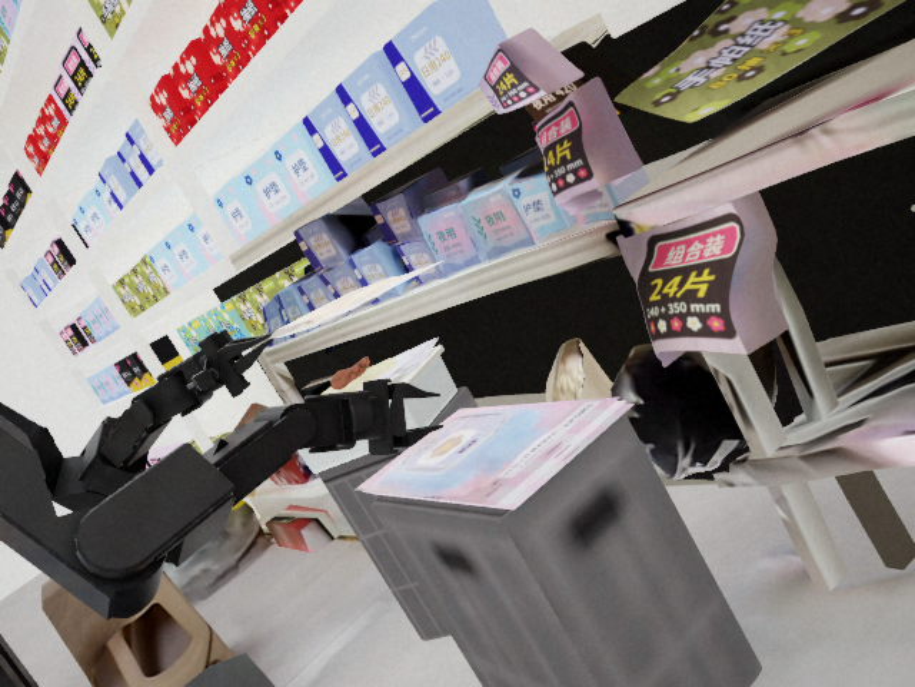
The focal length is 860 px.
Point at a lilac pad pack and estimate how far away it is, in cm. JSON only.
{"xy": [715, 301], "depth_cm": 111.9}
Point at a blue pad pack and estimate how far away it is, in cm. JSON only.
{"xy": [402, 215], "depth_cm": 165.7}
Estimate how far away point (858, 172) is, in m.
1.376
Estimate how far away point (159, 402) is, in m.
1.360
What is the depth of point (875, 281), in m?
1.452
